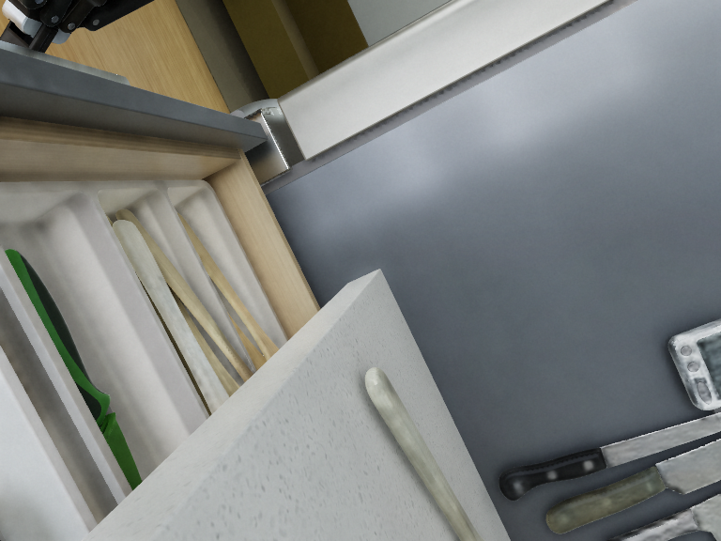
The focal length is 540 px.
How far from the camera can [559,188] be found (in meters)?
0.52

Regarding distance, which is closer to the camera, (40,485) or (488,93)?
(40,485)

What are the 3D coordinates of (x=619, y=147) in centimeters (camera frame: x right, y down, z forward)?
(24.1, -11.4, 50.3)

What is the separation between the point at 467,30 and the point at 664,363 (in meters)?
0.38

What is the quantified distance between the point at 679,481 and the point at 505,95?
1.371ft

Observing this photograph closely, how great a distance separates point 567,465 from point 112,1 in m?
0.56

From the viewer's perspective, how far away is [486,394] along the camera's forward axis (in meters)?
0.56

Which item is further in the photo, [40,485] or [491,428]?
[491,428]

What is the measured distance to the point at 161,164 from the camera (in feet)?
1.39

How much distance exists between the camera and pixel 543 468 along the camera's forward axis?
553 millimetres

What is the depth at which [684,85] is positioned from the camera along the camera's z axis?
0.48 meters

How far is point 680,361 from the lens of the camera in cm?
50.0

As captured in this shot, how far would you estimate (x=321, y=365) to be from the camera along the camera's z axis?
301 mm

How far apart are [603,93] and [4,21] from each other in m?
1.82

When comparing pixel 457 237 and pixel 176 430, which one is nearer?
pixel 176 430

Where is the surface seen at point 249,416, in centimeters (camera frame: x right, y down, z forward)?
(-4.5, 5.9, 21.8)

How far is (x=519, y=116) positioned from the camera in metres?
0.51
